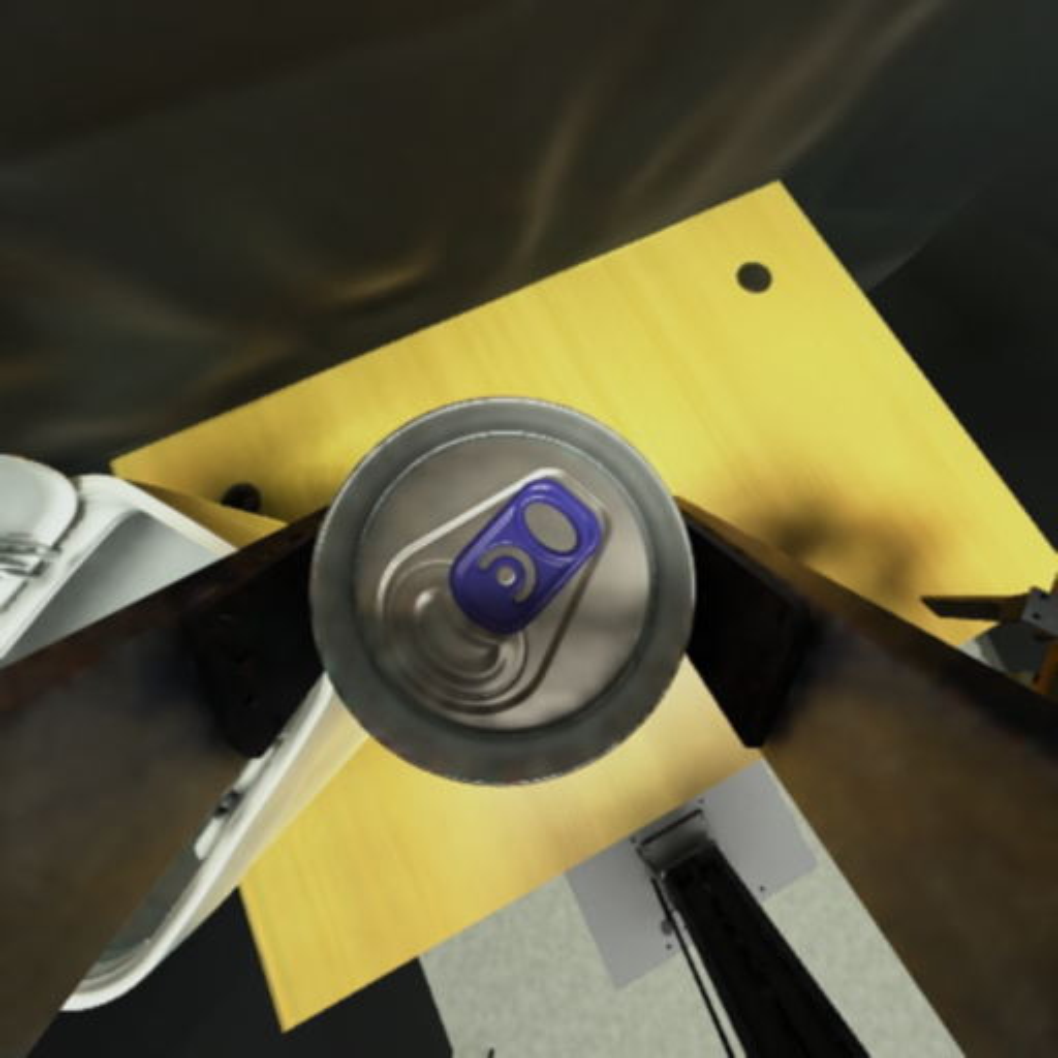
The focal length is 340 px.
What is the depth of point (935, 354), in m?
0.889
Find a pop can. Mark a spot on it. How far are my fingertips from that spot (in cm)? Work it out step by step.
Where the fingertips would meet: at (511, 548), depth ≈ 8.3 cm
Pop can: at (567, 569), depth ≈ 5.1 cm
Ahead = object depth - fingertip depth = 5.1 - 8.3 = -3.2 cm
Right of the fingertips ≈ 1.0 cm
Down from the fingertips ≈ 0.1 cm
Total distance = √(ahead² + right² + down²) = √((-3.2)² + 1.0² + 0.1²) = 3.4 cm
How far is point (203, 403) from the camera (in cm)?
49.1
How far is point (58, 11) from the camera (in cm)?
15.0
